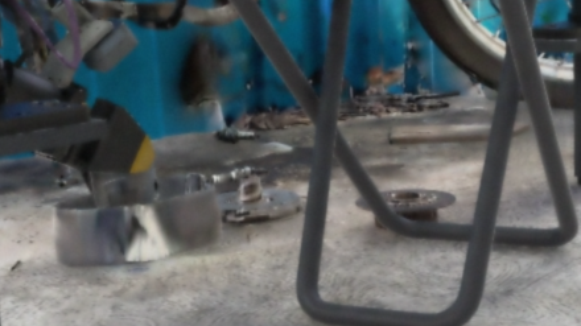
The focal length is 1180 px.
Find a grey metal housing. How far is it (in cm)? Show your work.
Location: (151, 225)
Opposite edges: (55, 244), (217, 205)
Size in pixels = sqrt((217 - 55)^2 + (244 - 205)^2) = 167 px
Actual size ≈ 14.9 cm
Depth = focal length * actual size / size in pixels = 1180 * 14.9 / 167 = 105.3 cm
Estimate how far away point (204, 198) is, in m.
1.061
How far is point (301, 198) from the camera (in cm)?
121.4
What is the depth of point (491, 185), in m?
0.818
